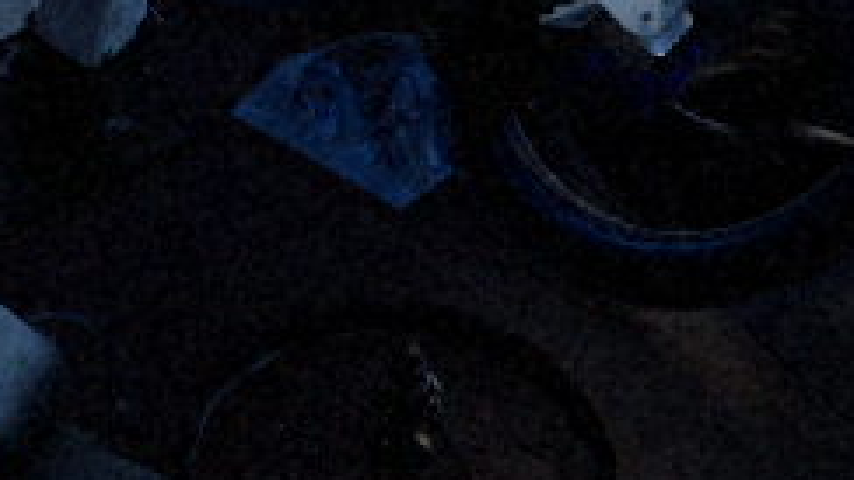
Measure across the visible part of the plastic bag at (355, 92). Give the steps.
Physical span: about 13.6 cm
Edge pixels: (291, 56), (443, 142)
Span in pixels = sqrt((443 - 291)^2 + (142 - 56)^2) = 175 px
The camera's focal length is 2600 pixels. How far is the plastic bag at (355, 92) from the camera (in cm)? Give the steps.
Distance from the camera = focal length * physical span / span in pixels = 2600 * 13.6 / 175 = 202.1 cm
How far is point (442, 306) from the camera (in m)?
1.802
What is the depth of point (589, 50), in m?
1.979
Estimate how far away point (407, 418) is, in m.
1.641
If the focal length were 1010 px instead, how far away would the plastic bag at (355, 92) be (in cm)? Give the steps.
Distance from the camera = focal length * physical span / span in pixels = 1010 * 13.6 / 175 = 78.5 cm
